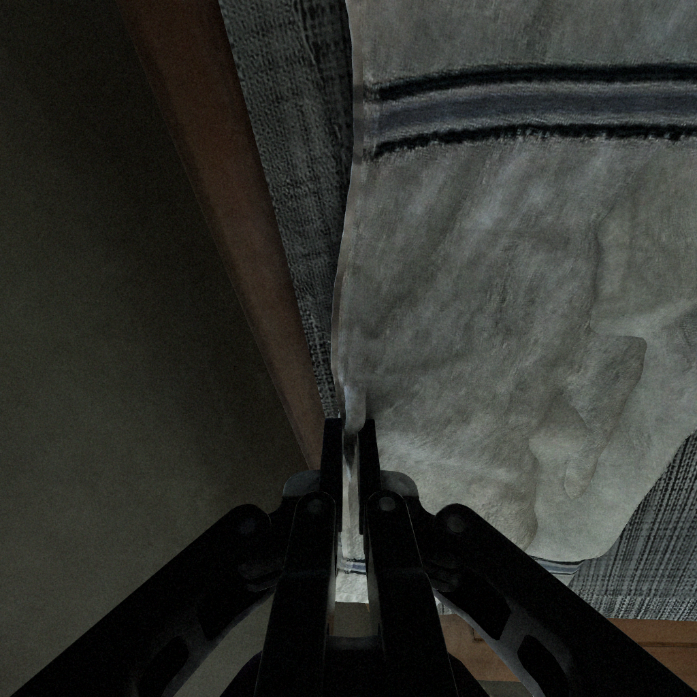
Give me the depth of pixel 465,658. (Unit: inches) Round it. 12 inches
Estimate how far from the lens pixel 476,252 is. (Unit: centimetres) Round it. 12 centimetres
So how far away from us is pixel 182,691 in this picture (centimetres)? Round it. 18 centimetres
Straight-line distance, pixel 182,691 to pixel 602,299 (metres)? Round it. 0.29 metres
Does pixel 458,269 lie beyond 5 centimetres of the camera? yes
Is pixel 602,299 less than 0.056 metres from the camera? no
